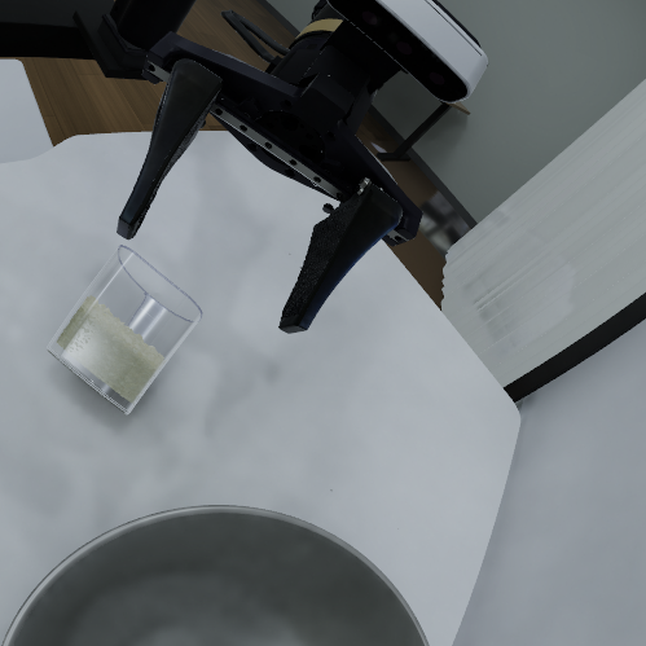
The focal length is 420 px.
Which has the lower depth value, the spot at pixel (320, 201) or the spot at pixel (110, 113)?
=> the spot at pixel (320, 201)
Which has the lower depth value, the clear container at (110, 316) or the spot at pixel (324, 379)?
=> the clear container at (110, 316)
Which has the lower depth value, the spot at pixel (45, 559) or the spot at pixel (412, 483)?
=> the spot at pixel (45, 559)
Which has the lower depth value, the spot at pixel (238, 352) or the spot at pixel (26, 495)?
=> the spot at pixel (26, 495)
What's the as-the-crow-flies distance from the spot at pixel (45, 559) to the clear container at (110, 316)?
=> 14.7 centimeters
